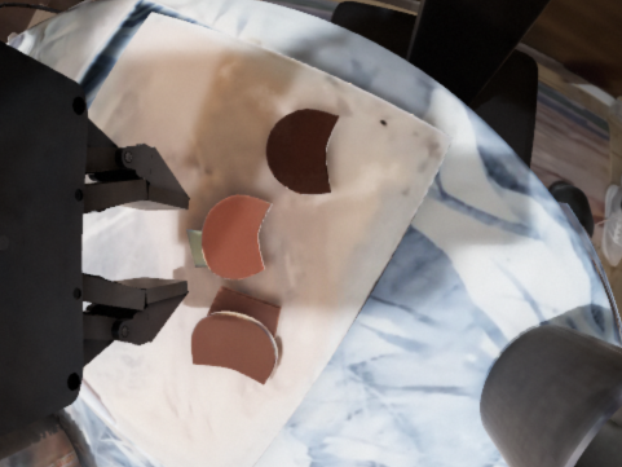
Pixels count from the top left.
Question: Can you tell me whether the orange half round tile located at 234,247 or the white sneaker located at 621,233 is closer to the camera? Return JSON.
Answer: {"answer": "orange half round tile"}

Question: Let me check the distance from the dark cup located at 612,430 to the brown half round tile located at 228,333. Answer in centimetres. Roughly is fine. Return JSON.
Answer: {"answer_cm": 22}

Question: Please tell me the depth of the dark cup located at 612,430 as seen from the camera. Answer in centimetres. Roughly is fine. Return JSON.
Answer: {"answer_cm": 11}

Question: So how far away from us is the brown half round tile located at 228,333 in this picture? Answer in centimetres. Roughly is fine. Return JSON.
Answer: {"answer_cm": 17}

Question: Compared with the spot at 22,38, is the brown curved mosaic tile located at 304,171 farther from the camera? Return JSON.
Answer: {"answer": false}

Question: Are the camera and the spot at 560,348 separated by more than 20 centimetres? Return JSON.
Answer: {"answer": false}

